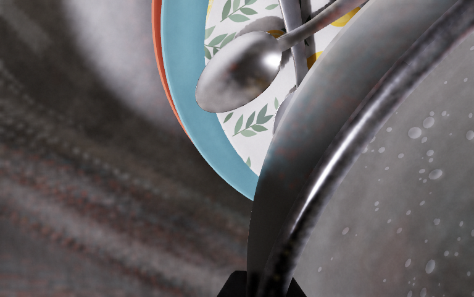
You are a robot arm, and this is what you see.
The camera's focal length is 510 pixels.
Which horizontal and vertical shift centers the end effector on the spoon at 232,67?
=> 0.012m to the left, then 0.010m up
